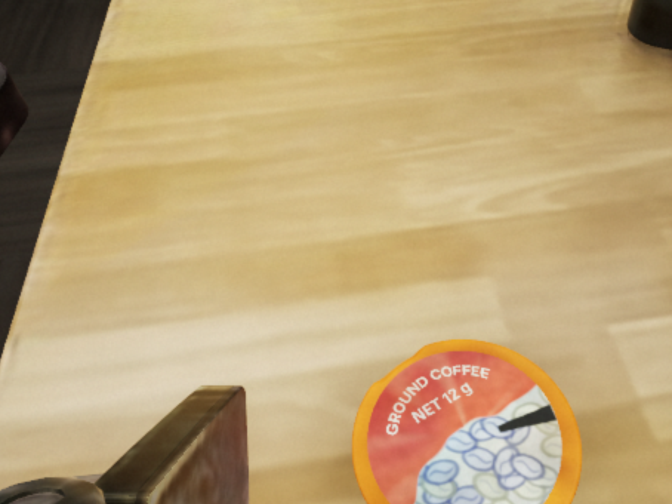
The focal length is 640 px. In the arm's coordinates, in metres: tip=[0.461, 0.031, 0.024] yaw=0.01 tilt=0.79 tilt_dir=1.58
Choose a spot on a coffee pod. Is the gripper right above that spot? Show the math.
Coffee pod: pixel (455, 412)
Where the gripper would land: (456, 486)
Error right in the image: about -0.001 m
Error up in the image: about 0.017 m
Image right, in the arm's axes = (cos(yaw), sin(yaw)) = (cos(0.01), sin(0.01)) = (1.000, 0.010)
Image up, in the arm's axes = (-sin(yaw), cos(yaw)) = (-0.010, 1.000)
Move = error right * image right + error up * image up = -0.001 * (1.000, 0.010) + 0.017 * (-0.010, 1.000) = (-0.001, 0.017) m
Goal = tip + move = (0.461, 0.031) + (-0.001, 0.017) = (0.460, 0.048) m
Length of the move = sqrt((-0.001)^2 + 0.017^2) = 0.017 m
Lined up (within 0.02 m)? 0.017 < 0.02, so yes
